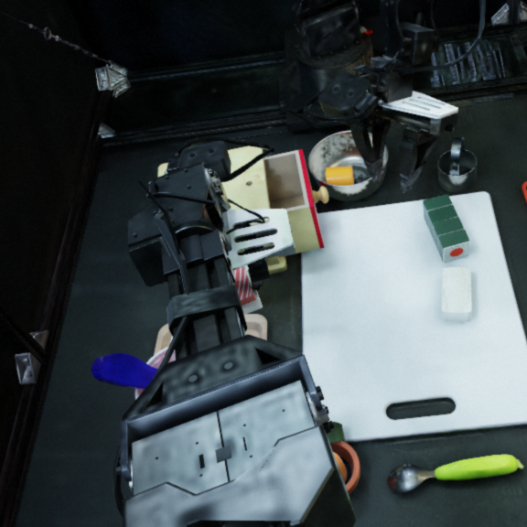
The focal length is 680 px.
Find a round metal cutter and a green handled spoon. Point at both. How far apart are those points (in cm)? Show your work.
Round metal cutter: at (447, 183), depth ≈ 100.2 cm
Green handled spoon: at (397, 480), depth ≈ 74.5 cm
Gap in the image plane ≈ 36.7 cm
Depth gap = 100.2 − 74.5 = 25.7 cm
Straight-line distance = √(gap in the image plane² + depth gap²) = √(36.7² + 25.7²) = 44.8 cm
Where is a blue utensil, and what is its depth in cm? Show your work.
Location: (132, 369)
Opposite edges: (119, 385), (128, 354)
Size in pixels = √((128 − 119)² + (385 − 354)²) = 32 px
Real size ≈ 3.4 cm
Depth = focal length × real size ÷ size in pixels = 680 × 3.4 ÷ 32 = 72.2 cm
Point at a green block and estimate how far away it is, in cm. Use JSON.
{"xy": [446, 248], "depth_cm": 89.3}
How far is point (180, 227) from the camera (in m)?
0.487
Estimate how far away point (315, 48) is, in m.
1.064
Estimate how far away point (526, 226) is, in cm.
95.4
